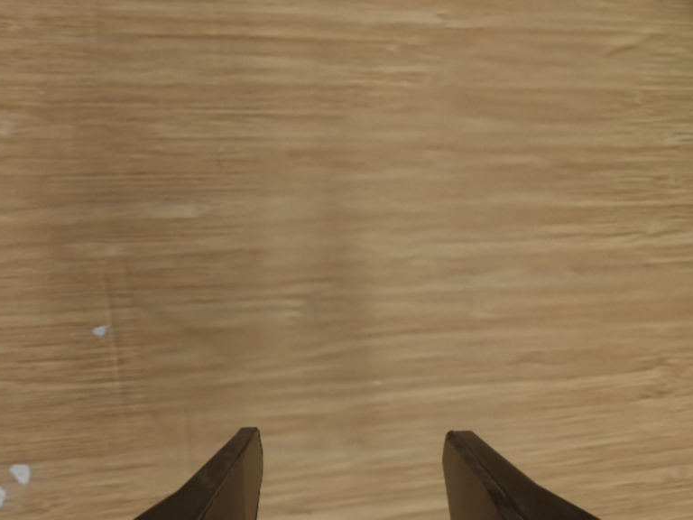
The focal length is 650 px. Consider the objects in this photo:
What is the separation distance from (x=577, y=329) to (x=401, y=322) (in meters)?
0.072

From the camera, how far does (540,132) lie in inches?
9.72

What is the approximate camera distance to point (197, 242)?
223mm

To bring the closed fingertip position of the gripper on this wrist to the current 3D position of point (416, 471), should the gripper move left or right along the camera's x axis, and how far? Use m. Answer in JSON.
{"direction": "right", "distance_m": 0.023}

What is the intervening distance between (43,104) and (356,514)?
0.177m

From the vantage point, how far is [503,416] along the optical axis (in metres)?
0.246

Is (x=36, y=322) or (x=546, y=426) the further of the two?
(x=546, y=426)

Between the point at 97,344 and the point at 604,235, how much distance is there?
0.191m

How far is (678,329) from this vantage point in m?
0.260

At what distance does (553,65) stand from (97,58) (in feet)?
0.542

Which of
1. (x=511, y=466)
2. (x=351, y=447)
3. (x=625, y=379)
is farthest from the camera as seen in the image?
(x=625, y=379)

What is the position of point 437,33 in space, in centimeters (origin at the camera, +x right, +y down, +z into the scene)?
(3.4, -8.3, 23.8)

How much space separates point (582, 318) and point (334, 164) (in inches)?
4.50

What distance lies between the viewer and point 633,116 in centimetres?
25.4

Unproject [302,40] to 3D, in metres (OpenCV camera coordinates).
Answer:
(-0.015, -0.077, 0.229)

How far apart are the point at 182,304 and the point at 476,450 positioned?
13.0cm

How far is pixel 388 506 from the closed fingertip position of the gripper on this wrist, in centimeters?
11.5

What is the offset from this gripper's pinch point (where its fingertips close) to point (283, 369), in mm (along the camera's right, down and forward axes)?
(-25, 4, 91)

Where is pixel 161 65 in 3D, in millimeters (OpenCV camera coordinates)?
(-62, -65, 220)

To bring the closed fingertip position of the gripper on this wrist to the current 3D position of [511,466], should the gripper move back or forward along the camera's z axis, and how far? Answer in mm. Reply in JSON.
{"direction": "back", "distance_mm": 26}

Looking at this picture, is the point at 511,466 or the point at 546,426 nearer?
the point at 511,466

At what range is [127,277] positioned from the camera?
219 mm

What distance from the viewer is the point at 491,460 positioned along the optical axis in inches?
4.57

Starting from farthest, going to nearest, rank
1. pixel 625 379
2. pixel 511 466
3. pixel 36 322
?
pixel 625 379, pixel 36 322, pixel 511 466

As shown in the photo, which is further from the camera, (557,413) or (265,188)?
(557,413)

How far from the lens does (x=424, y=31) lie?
9.34 inches

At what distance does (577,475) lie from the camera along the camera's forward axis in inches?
9.95
